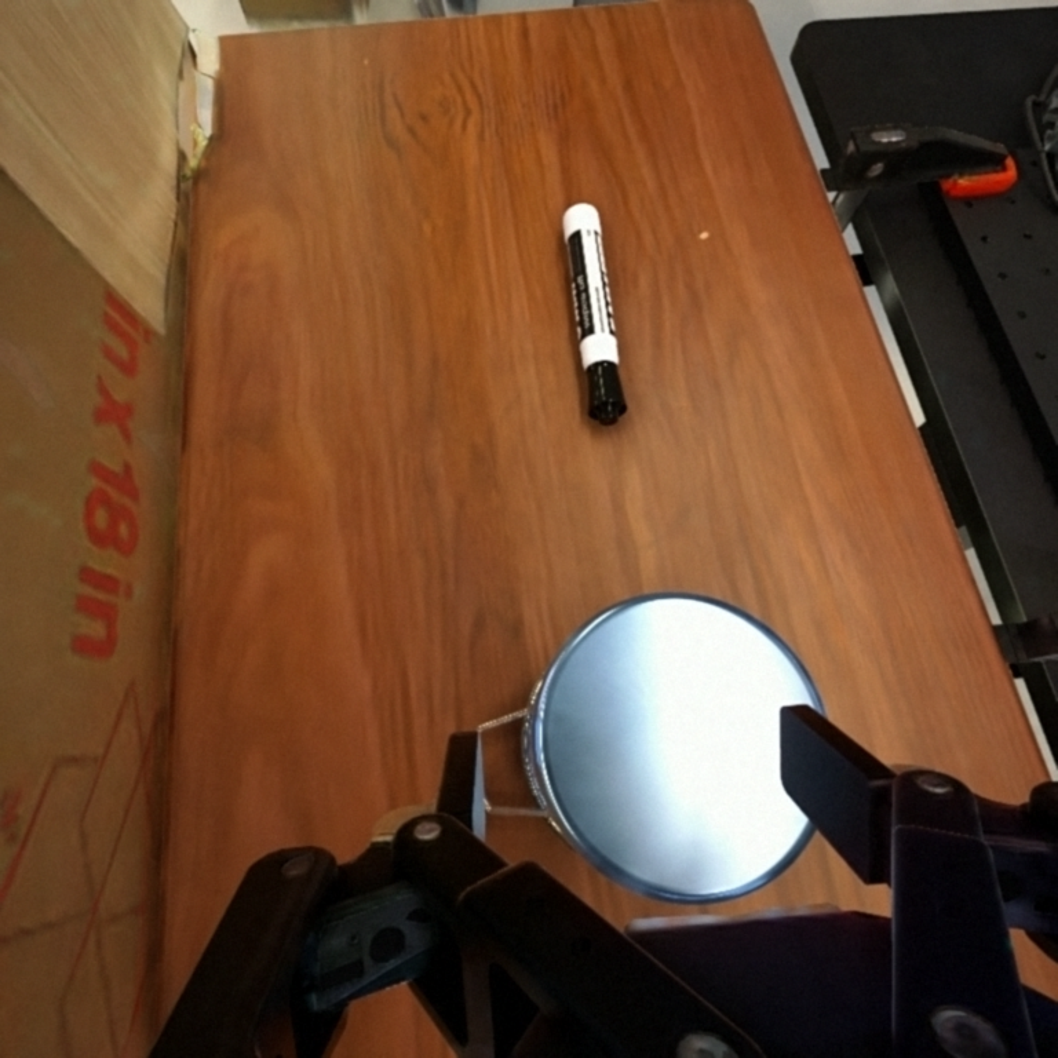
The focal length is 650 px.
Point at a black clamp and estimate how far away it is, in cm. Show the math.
Position in the image: (898, 163)
Endpoints: (825, 186), (993, 143)
Size in the image = √((993 - 825)² + (186 - 143)²) = 173 px
True size ≈ 9.3 cm
Depth = focal length × true size / size in the image = 650 × 9.3 / 173 = 34.9 cm
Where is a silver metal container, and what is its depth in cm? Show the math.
Position in the image: (655, 750)
Endpoints: (595, 870), (740, 608)
Size in the image = √((740 - 595)² + (870 - 608)²) = 299 px
True size ≈ 8.9 cm
Depth = focal length × true size / size in the image = 650 × 8.9 / 299 = 19.3 cm
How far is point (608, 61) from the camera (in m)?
0.388
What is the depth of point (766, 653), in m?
0.201
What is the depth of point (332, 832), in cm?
24.5
